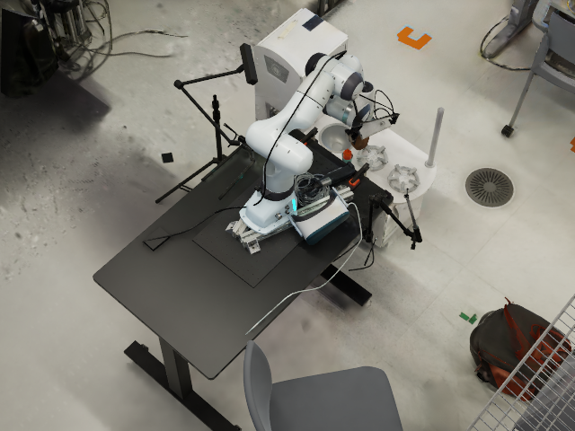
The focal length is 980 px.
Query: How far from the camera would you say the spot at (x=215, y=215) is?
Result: 11.9 ft
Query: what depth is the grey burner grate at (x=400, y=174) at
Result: 13.5 ft
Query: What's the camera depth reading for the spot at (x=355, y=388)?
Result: 11.7 ft
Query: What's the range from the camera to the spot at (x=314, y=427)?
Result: 11.4 ft
